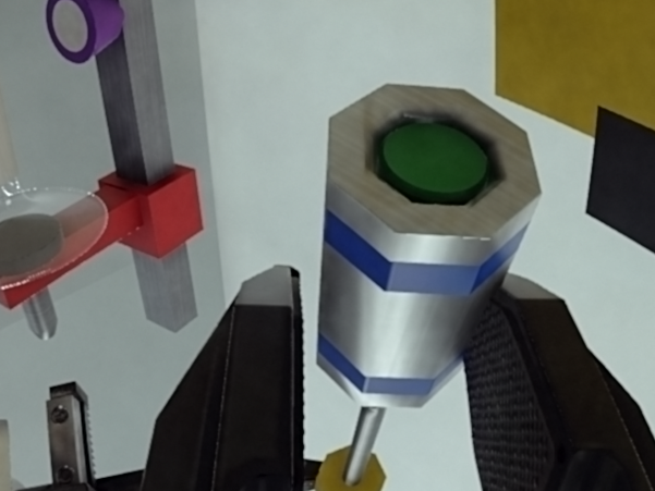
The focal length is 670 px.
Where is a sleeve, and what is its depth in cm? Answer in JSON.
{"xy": [380, 243], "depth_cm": 7.0}
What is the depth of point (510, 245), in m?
0.074
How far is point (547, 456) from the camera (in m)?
0.061
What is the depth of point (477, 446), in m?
0.090
